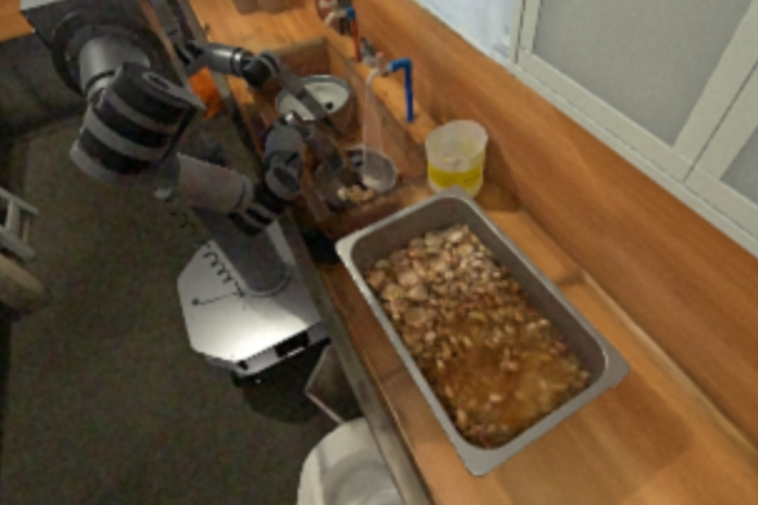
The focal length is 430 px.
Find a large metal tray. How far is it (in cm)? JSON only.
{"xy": [456, 206], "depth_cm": 99.8}
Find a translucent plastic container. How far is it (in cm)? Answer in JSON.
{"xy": [449, 161], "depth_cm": 104.3}
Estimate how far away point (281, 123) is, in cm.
104.0
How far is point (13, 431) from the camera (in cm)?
170.3
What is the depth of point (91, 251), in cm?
224.2
